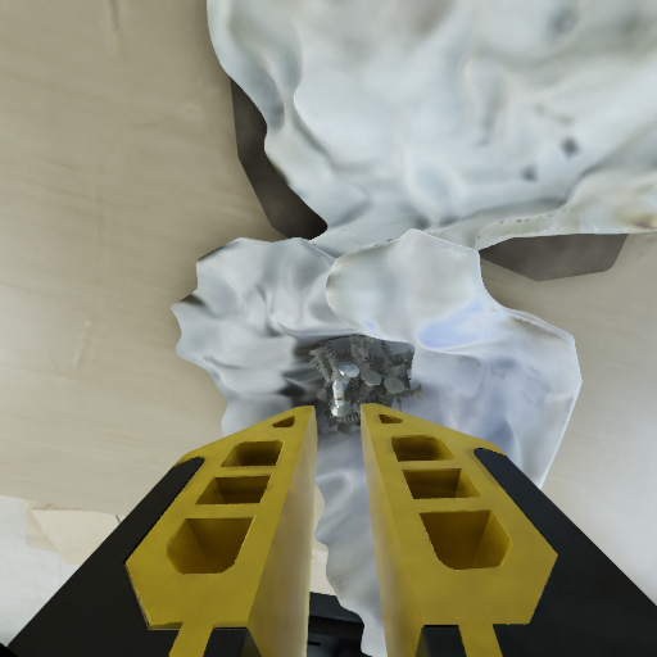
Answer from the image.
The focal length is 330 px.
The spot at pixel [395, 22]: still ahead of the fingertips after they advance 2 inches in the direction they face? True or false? False
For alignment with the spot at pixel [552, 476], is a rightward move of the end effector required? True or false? True
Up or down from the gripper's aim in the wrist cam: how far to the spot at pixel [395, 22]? Up 3.8 inches
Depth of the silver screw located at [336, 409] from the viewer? 4.4 inches
